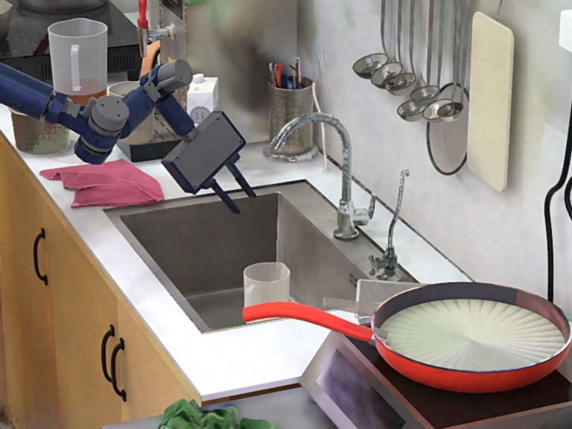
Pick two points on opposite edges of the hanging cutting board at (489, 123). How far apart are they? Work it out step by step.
Real size ≈ 29.9 cm
Endpoints: (487, 182), (493, 19)
Size in the image = √((493 - 487)² + (182 - 19)²) = 163 px
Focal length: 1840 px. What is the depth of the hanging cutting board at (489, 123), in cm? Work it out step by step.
Depth = focal length × real size / size in the image = 1840 × 29.9 / 163 = 337.5 cm
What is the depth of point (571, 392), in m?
2.88
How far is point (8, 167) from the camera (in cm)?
418.9
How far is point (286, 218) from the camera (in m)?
3.85
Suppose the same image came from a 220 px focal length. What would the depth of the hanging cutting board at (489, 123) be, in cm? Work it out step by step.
Depth = focal length × real size / size in the image = 220 × 29.9 / 163 = 40.4 cm
